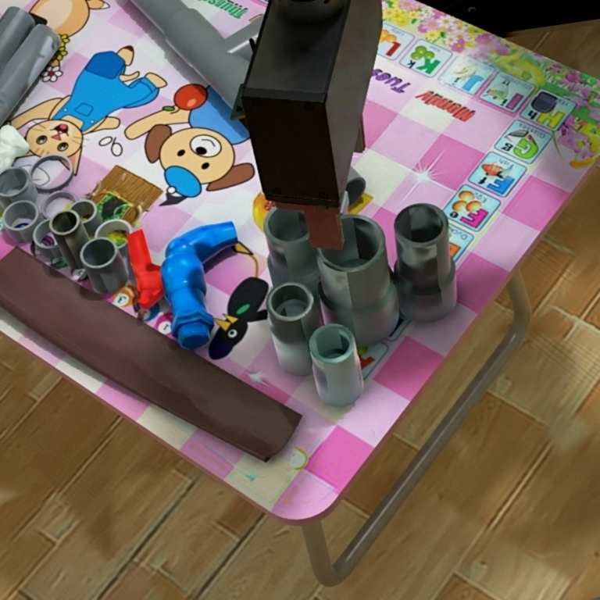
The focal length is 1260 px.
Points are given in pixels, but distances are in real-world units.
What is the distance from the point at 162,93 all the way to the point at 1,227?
0.586 feet

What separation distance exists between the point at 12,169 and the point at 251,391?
283mm

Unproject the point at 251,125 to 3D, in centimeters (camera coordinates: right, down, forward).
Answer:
(-2.5, -9.0, 65.0)

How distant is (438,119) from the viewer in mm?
1016

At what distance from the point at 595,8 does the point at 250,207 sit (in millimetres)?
528

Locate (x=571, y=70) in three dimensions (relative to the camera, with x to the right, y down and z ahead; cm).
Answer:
(22.0, -18.6, 102.7)

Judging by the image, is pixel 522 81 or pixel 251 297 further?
pixel 522 81

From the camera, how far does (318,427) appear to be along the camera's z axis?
2.888 feet

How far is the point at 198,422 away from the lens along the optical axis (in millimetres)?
887

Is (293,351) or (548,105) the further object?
(548,105)

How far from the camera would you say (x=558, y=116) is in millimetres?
1003

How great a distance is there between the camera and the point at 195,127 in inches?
41.07

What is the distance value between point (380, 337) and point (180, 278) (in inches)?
5.97

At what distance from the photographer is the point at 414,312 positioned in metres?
0.906

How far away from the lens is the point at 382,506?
1.181 metres

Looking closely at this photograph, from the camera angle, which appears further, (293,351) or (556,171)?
(556,171)

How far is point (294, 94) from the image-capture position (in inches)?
24.74
